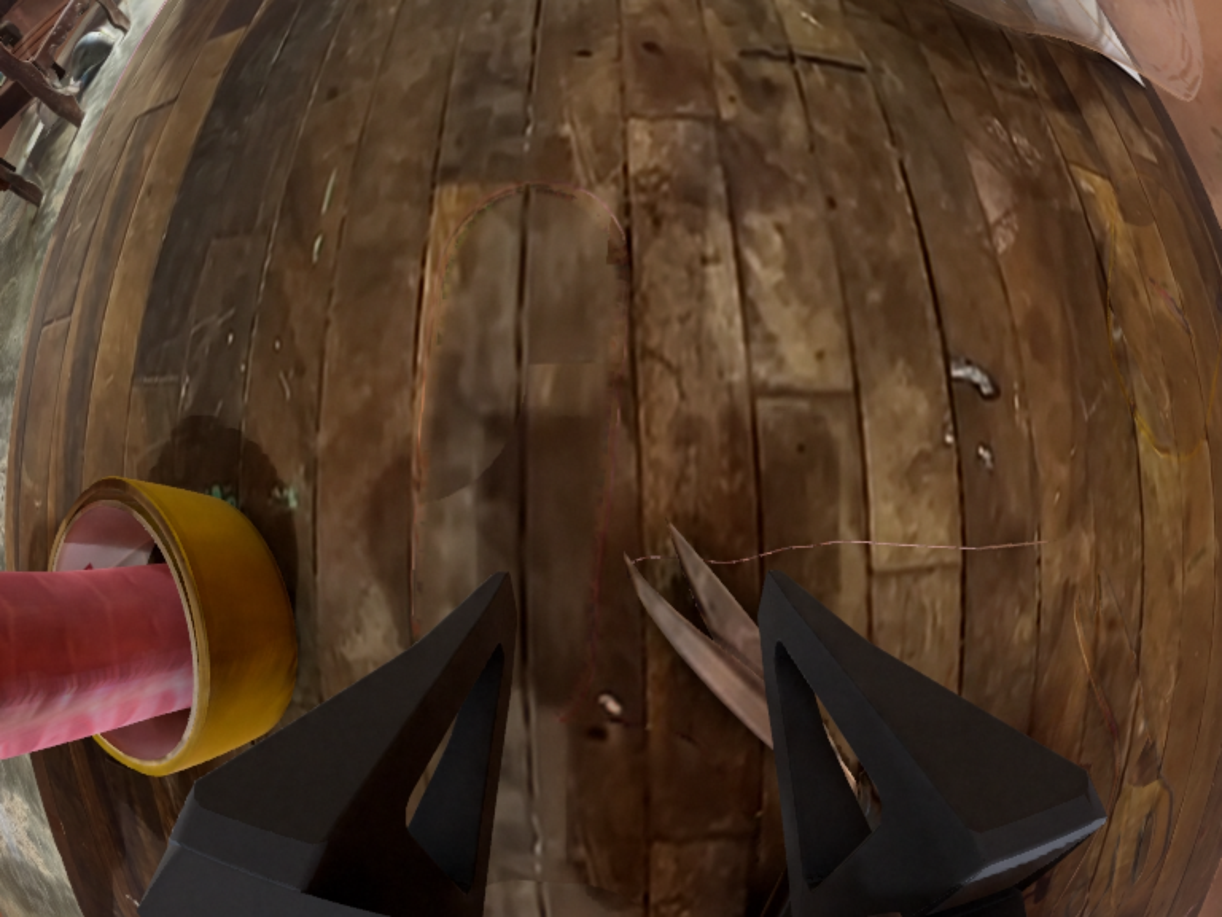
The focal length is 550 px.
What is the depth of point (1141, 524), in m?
0.152
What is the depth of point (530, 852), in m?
0.147
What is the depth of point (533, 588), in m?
0.158
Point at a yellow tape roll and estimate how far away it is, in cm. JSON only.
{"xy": [250, 653], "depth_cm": 13.1}
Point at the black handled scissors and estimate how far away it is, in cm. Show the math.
Position in the image: (737, 655)
Opposite edges: (685, 660), (746, 611)
Size in the image = sqrt((746 - 685)**2 + (660 - 611)**2) = 78 px
Real size ~ 2.2 cm
Distance from the camera = focal length * real size / size in the image = 550 * 2.2 / 78 = 15.5 cm
